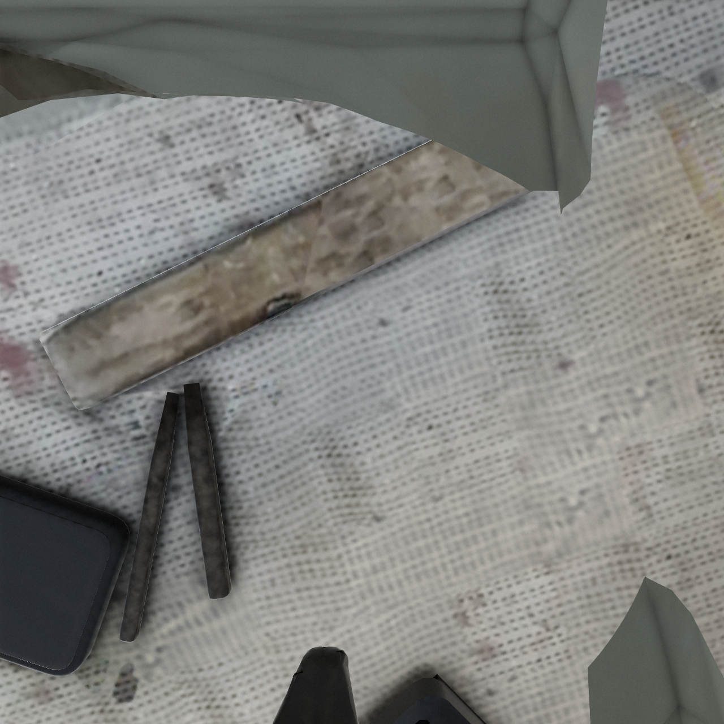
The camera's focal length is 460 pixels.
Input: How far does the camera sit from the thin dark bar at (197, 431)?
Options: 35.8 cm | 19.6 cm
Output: 19.6 cm
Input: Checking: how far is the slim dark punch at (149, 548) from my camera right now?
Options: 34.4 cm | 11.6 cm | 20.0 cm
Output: 20.0 cm
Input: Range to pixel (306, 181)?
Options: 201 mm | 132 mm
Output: 201 mm
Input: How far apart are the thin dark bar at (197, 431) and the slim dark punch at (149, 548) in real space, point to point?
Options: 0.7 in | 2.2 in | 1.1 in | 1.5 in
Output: 2.2 in
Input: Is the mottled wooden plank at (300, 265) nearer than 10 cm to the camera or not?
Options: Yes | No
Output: No
